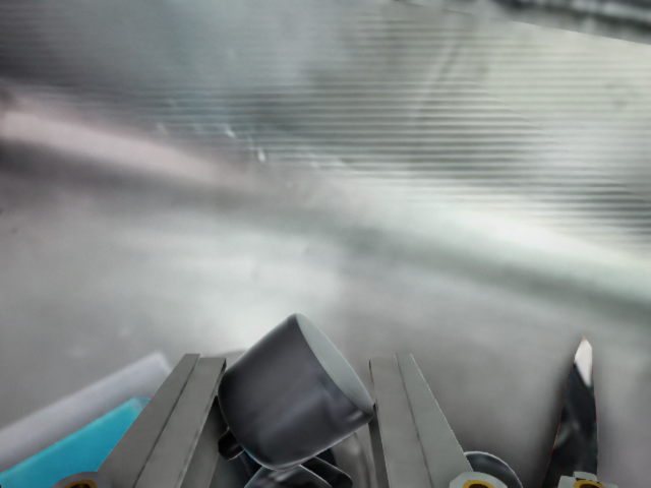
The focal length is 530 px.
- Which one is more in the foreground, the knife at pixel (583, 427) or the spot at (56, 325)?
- The knife at pixel (583, 427)
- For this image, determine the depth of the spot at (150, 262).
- 10 in
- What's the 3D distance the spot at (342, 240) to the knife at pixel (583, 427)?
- 5 in
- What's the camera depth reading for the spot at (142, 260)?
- 10 in
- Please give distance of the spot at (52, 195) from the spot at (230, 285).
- 4 in
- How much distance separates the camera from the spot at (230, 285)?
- 10 in
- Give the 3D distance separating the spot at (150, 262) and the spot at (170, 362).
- 2 in
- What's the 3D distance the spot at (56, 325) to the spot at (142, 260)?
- 2 in
